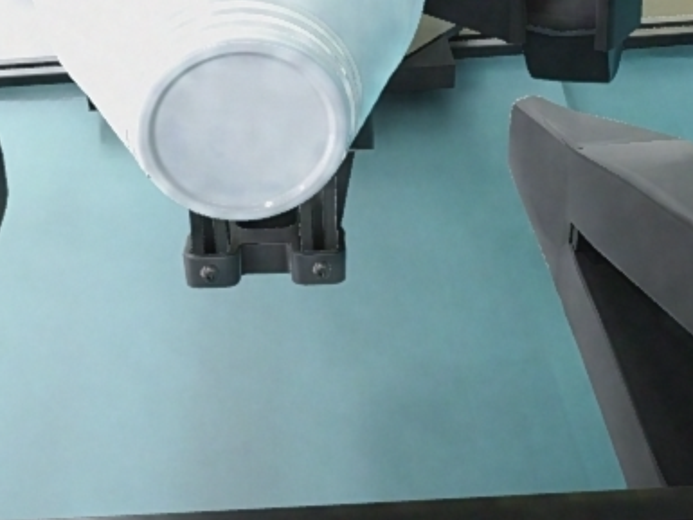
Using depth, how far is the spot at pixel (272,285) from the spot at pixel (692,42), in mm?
286 mm
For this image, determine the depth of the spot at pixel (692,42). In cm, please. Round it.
68 cm
